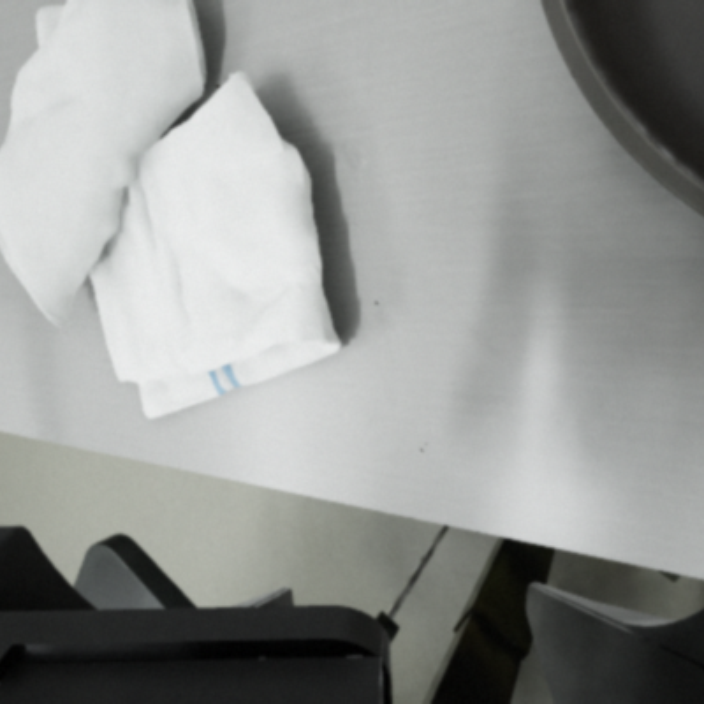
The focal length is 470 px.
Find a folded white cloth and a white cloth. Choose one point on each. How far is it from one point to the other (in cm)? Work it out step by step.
Folded white cloth: pixel (182, 298), depth: about 29.5 cm
White cloth: pixel (97, 102), depth: about 25.4 cm
Offset in the image plane: about 10.4 cm
Depth offset = 29.5 - 25.4 = 4.1 cm
Straight-line distance = sqrt(offset in the image plane^2 + depth offset^2) = sqrt(10.4^2 + 4.1^2) = 11.2 cm
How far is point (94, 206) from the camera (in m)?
0.278
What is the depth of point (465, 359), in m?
0.242
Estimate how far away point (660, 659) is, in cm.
7.5
